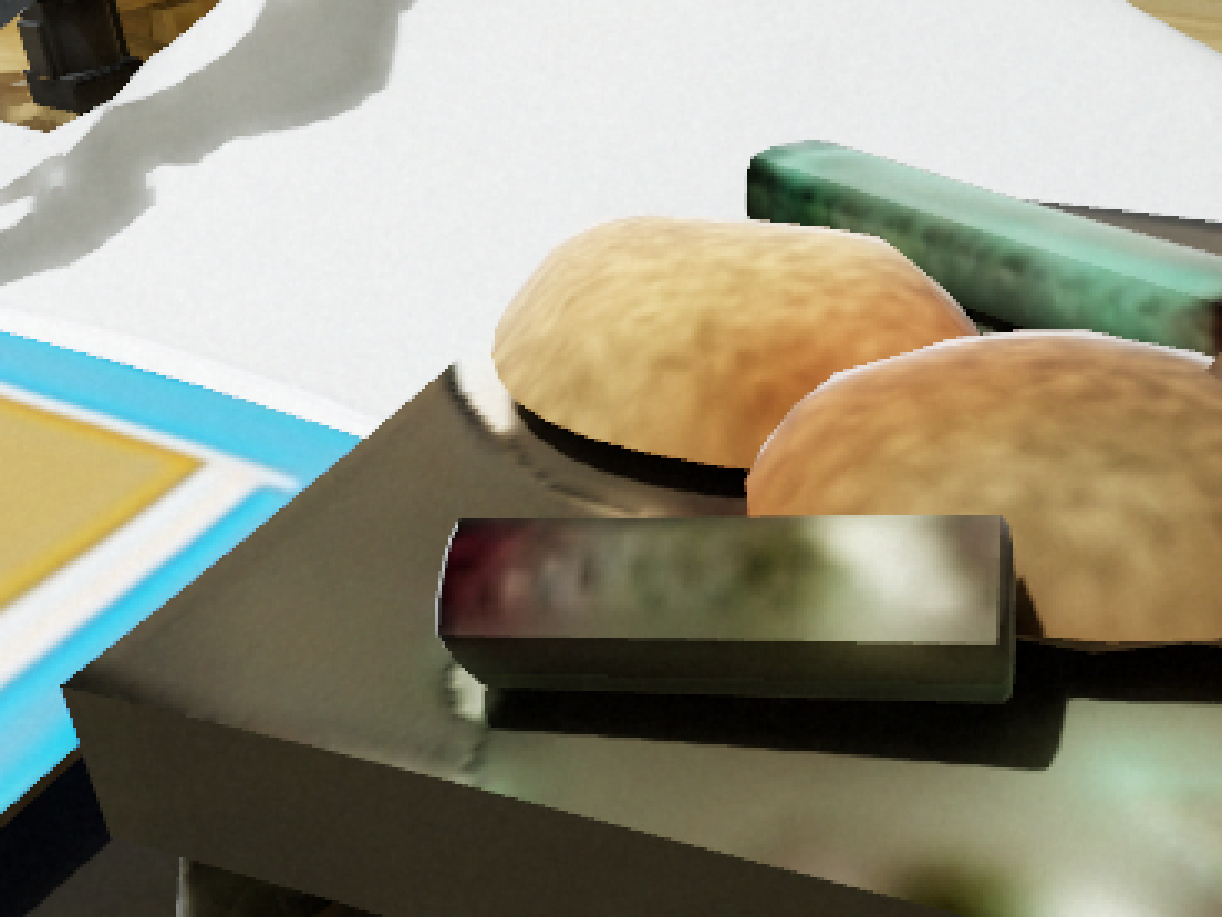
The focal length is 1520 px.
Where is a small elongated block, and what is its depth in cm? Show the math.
Position in the image: (904, 603)
Endpoints: (435, 609), (1015, 609)
Span in pixels = 1015 − 435 = 580 px
True span ≈ 5.4 cm
Distance = focal length × true span ÷ span in pixels = 1520 × 5.4 ÷ 580 = 14.2 cm
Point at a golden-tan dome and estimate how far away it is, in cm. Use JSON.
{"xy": [1210, 513], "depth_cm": 14.4}
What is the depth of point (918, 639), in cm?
13.3
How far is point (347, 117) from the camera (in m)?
0.450
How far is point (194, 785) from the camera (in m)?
0.163
